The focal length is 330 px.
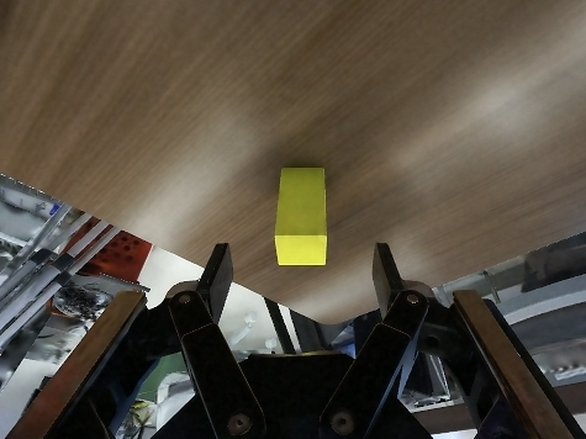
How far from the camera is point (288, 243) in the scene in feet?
0.619

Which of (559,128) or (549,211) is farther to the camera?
(549,211)

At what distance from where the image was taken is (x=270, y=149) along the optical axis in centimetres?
21.2

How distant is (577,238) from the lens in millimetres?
1360

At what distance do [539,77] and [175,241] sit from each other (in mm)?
281

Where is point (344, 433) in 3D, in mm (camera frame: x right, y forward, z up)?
(13, 80, -51)

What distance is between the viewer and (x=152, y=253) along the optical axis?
1.550m

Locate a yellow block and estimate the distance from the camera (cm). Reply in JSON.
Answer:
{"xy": [296, 242], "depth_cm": 18.7}

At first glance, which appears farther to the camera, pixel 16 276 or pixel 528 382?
pixel 16 276

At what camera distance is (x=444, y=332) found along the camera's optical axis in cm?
11.9

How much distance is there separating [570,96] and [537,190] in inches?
2.97

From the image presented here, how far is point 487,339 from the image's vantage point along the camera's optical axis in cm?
10.2

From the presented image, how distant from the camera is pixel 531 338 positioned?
0.979 meters

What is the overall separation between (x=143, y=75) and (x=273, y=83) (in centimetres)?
7.0

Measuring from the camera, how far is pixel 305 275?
12.81 inches

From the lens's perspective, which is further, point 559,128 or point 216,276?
point 559,128

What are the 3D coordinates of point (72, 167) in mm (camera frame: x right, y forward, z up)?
(-149, 231, 36)

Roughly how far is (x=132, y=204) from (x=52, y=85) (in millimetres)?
95
